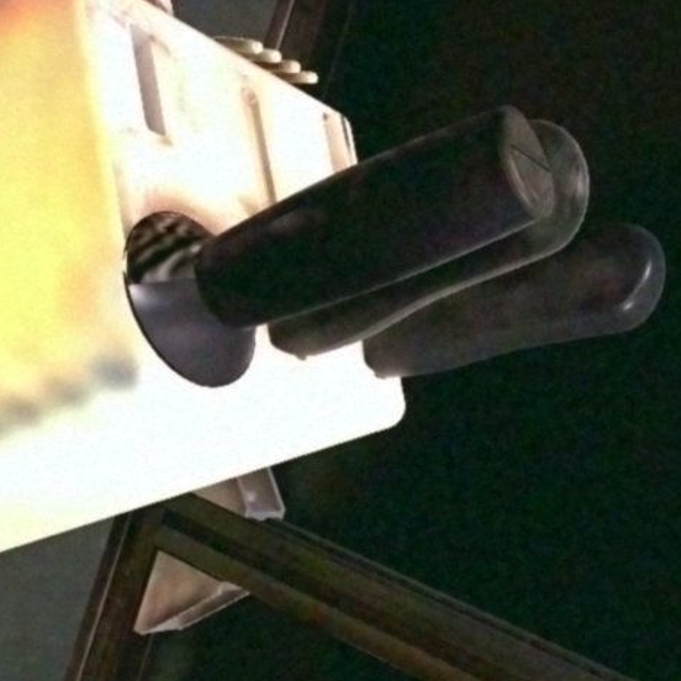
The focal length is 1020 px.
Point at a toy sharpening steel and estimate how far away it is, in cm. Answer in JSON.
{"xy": [425, 187], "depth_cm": 12.2}
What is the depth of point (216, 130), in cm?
16.4
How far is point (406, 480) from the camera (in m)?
0.315
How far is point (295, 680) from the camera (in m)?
0.326
